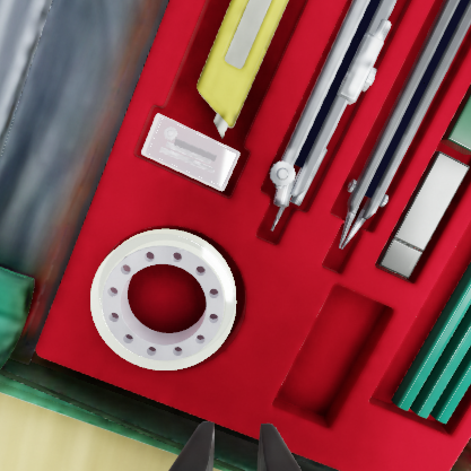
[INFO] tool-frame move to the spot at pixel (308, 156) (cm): 2 right; 6 up; 5 forward
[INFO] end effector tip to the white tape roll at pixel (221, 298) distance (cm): 5
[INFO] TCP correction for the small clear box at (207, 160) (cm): 1 left; 6 up
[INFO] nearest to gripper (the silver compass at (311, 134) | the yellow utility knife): silver compass
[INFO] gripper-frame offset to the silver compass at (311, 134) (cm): 2 right; 6 up; 5 forward
